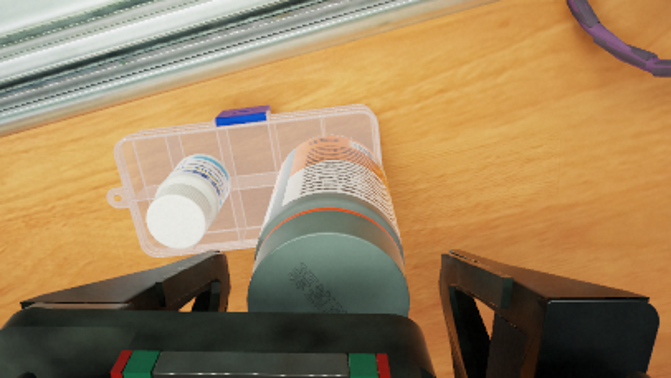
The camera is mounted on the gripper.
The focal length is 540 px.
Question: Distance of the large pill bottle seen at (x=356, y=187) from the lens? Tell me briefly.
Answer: Around 19 centimetres.

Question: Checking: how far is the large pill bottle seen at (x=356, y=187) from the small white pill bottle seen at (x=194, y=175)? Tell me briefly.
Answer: About 8 centimetres.

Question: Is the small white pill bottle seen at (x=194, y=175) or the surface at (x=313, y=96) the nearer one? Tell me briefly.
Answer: Pretty sure it's the small white pill bottle seen at (x=194, y=175).

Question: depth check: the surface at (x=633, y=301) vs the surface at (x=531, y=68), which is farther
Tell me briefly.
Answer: The surface at (x=531, y=68).

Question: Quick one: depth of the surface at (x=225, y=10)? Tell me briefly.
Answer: Maybe 25 centimetres.

